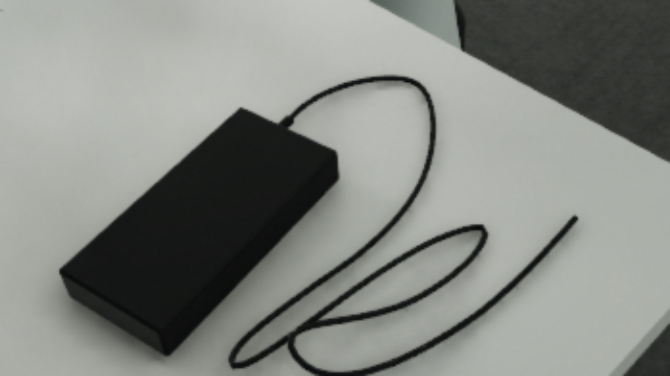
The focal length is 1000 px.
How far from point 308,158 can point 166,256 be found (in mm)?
123

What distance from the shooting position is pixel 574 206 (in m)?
0.695

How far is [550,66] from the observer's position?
6.386ft

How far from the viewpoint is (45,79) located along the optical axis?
2.716 feet

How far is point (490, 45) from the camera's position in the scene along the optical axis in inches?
78.84

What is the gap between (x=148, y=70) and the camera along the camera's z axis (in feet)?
2.716

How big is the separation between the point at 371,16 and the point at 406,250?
263mm

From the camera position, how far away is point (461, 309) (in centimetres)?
64.0

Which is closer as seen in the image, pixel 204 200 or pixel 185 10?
pixel 204 200

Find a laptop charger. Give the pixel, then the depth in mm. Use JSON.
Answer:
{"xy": [231, 187], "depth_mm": 687}

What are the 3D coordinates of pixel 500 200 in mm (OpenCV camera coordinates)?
(117, 9, 703)

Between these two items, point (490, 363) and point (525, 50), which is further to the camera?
point (525, 50)

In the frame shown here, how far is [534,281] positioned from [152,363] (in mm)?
251

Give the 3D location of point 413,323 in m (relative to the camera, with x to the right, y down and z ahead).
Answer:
(0.050, 0.086, 0.635)

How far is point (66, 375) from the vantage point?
626 millimetres

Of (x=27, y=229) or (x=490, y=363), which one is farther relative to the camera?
(x=27, y=229)

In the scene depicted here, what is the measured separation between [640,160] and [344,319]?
263 millimetres

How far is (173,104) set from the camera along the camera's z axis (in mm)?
796
